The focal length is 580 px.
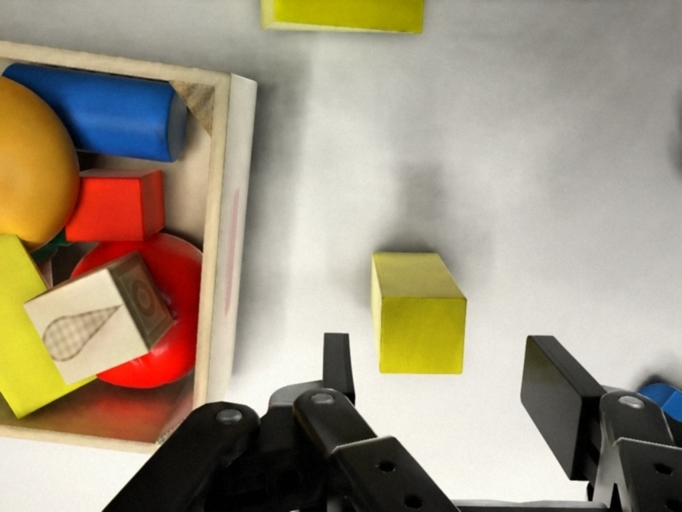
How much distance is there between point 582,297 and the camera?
0.257 metres

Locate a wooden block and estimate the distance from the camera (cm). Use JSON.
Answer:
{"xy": [116, 297], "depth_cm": 17.6}

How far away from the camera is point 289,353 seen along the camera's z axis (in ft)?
0.858

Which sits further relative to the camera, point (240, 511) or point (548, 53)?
point (548, 53)

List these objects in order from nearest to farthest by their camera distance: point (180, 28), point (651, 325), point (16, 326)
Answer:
point (16, 326) → point (180, 28) → point (651, 325)

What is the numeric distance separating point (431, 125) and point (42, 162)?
0.146 m

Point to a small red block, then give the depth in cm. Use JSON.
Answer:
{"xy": [95, 215], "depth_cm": 21.1}

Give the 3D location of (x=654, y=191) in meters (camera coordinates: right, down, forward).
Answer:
(0.134, -0.028, 0.246)

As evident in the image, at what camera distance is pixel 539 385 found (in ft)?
0.505

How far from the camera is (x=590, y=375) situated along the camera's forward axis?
5.44 inches

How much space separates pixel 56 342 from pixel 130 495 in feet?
0.349

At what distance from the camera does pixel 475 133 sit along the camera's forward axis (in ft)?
0.782

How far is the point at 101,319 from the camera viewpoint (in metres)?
0.178

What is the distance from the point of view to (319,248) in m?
0.249

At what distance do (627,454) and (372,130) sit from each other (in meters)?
0.169

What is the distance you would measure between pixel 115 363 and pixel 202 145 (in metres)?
0.096

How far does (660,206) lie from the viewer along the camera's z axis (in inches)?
9.75

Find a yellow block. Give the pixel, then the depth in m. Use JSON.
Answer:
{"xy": [413, 313], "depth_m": 0.193}

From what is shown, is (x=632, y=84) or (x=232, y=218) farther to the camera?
(x=632, y=84)

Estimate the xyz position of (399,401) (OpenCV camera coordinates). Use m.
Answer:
(0.027, 0.068, 0.268)
